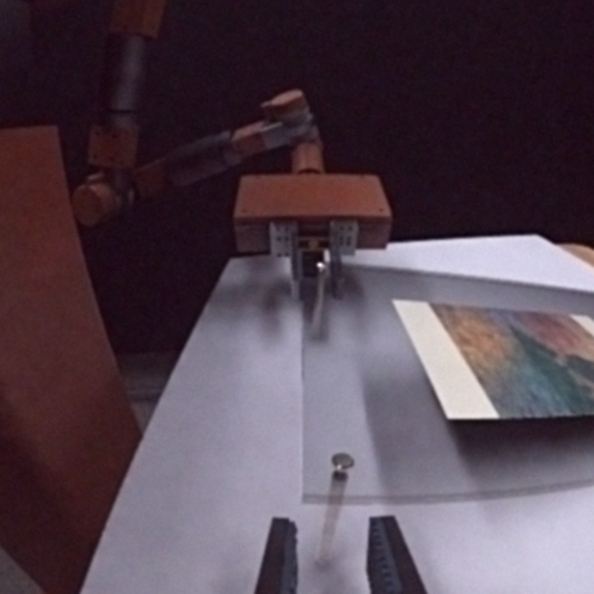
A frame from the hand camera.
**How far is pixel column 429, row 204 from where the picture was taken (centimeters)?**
Approximately 125.1 cm

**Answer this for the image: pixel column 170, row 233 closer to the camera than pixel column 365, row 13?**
No

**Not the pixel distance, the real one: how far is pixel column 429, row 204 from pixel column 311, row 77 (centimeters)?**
Approximately 54.3 cm

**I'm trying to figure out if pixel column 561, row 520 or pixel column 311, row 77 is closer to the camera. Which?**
Pixel column 561, row 520

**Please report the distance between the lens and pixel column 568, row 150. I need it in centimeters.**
Approximately 115.0 cm

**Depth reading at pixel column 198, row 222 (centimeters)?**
Approximately 128.4 cm

